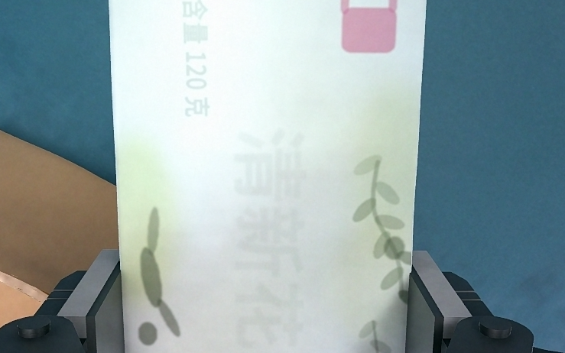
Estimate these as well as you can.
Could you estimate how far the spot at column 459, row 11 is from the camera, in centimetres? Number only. 38.8
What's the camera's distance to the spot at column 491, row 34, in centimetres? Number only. 39.1
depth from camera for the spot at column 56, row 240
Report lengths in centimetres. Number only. 30.4
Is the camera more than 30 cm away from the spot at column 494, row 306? Yes
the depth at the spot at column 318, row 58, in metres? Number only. 0.129
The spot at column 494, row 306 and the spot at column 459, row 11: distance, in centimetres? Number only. 18.1
